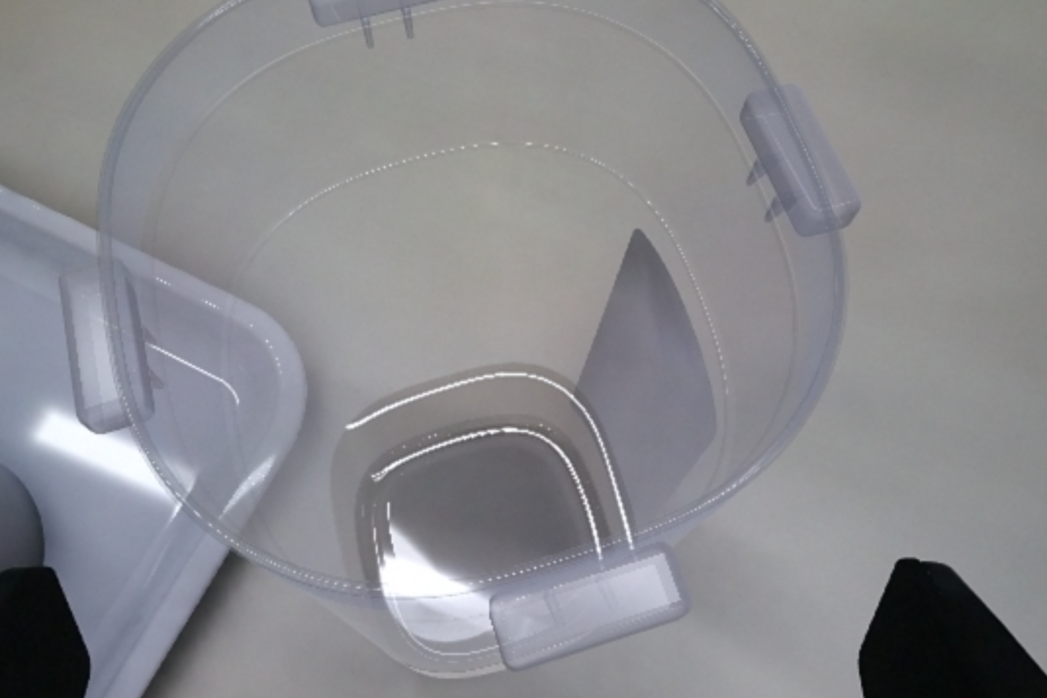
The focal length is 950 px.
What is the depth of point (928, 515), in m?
0.255
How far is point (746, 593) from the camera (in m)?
0.247
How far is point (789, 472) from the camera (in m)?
0.260
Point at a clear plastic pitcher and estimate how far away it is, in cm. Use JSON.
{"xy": [445, 255], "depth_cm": 18.1}
